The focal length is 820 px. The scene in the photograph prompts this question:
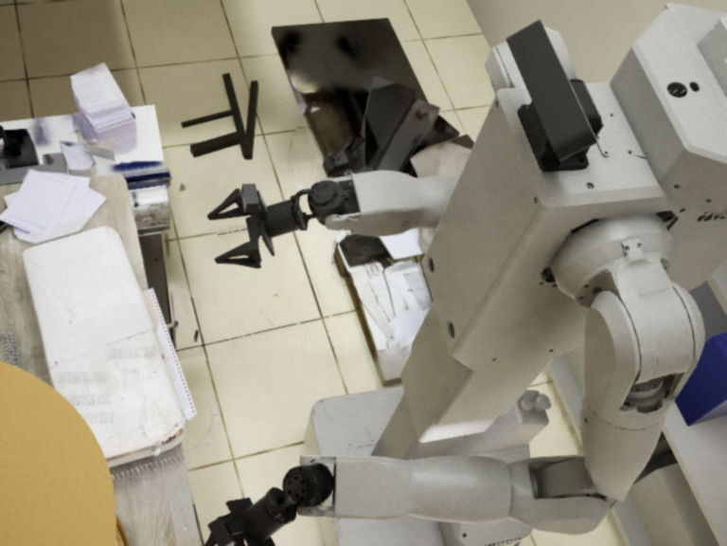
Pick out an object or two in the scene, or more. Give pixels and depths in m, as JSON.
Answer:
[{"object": "white padded block", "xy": [75, 328], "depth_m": 1.489}, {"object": "scrap papers", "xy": [397, 290], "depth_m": 2.614}]

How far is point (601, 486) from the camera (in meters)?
1.233

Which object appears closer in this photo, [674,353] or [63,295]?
[674,353]

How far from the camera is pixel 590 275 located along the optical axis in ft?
3.344

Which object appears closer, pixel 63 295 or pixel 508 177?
pixel 508 177

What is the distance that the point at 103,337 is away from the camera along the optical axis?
1.489 metres

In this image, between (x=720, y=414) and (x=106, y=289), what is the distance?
1565mm

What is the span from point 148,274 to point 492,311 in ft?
4.051

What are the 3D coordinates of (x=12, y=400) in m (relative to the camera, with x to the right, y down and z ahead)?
(-0.457, 0.166, 1.068)

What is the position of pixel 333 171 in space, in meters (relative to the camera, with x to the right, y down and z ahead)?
(-0.104, -0.355, 2.860)

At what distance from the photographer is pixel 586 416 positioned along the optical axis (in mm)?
1139

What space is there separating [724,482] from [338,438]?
0.999 metres

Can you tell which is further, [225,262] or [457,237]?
[225,262]

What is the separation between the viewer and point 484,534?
2058 mm

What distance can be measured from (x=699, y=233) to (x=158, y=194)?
1.345m

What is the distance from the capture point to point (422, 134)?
2.901 metres

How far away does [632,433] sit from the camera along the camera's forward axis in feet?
3.590

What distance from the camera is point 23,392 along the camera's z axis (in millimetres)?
1075
